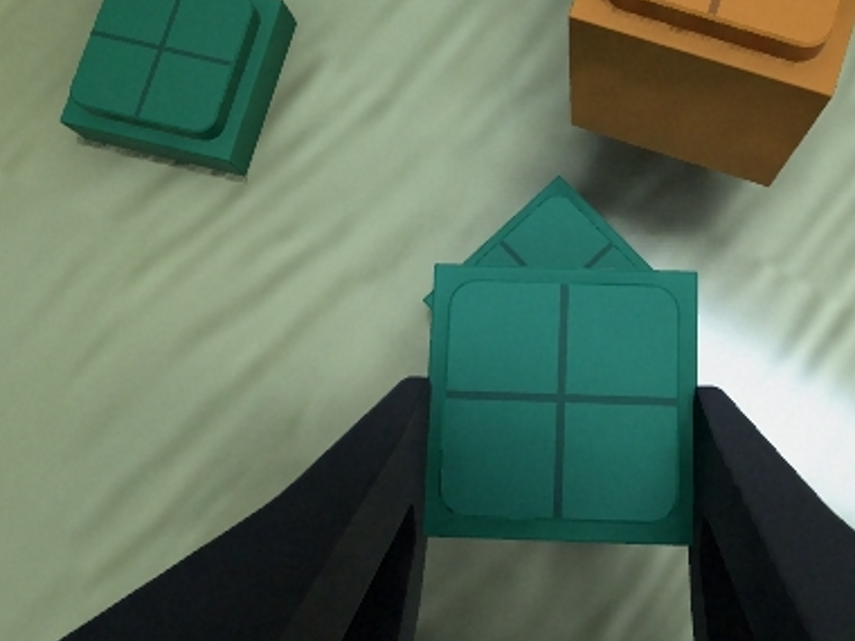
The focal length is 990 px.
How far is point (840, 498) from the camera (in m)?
0.17
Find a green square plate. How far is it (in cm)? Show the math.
Position in the image: (615, 351)
Endpoints: (557, 541), (565, 267)
Apparent size = √((565 - 557)² + (541 - 267)²) = 274 px
True size ≈ 3.1 cm
Depth = focal length · true size / apparent size = 990 · 3.1 / 274 = 11.2 cm
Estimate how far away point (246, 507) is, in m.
0.17
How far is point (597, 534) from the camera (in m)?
0.11
